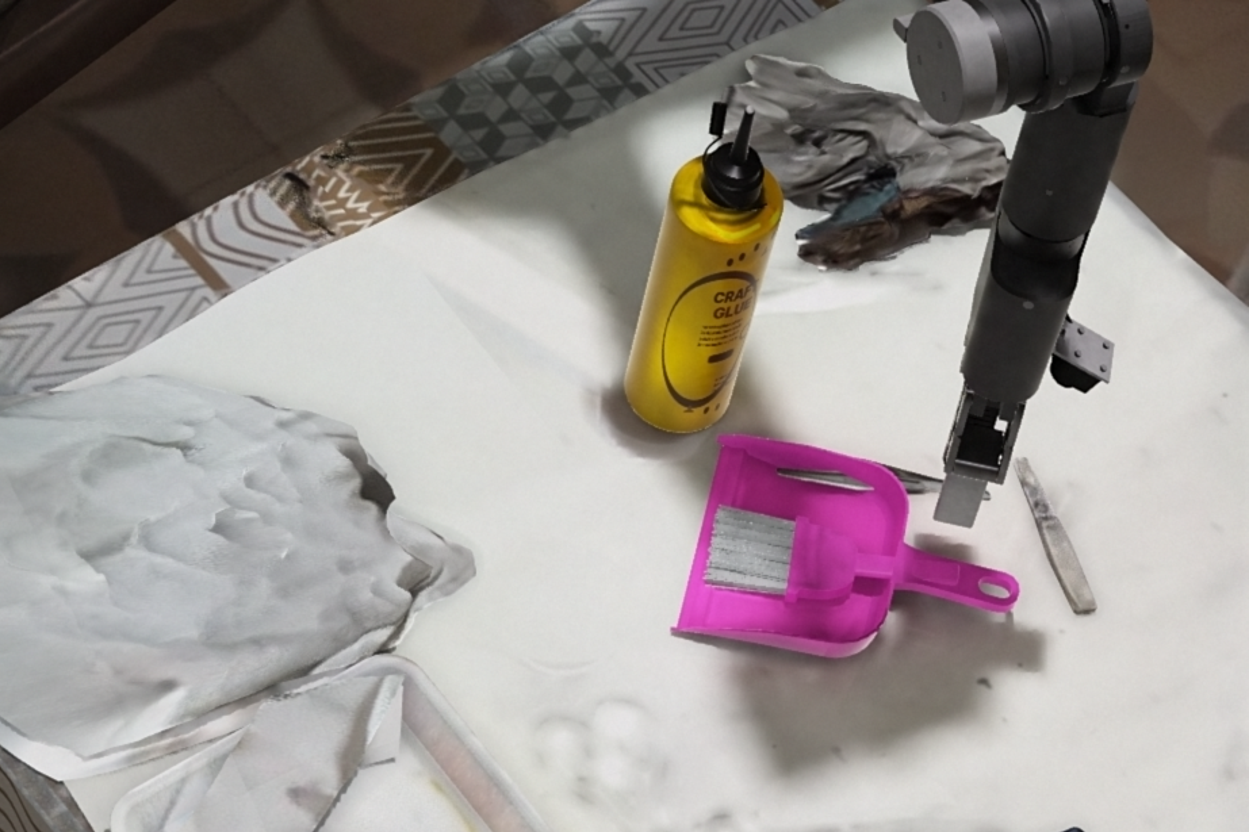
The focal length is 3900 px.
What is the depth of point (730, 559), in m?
2.139
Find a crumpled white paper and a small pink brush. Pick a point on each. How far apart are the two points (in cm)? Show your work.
Crumpled white paper: pixel (307, 754), depth ≈ 202.4 cm
Small pink brush: pixel (767, 549), depth ≈ 214.5 cm
Offset in the image plane ≈ 26.7 cm
Depth offset = 214.5 - 202.4 = 12.1 cm
Straight-line distance = √(offset in the image plane² + depth offset²) = √(26.7² + 12.1²) = 29.3 cm
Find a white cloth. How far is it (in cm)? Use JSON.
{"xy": [112, 530], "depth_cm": 207.5}
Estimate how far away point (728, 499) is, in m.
2.170
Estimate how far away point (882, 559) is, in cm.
214.0
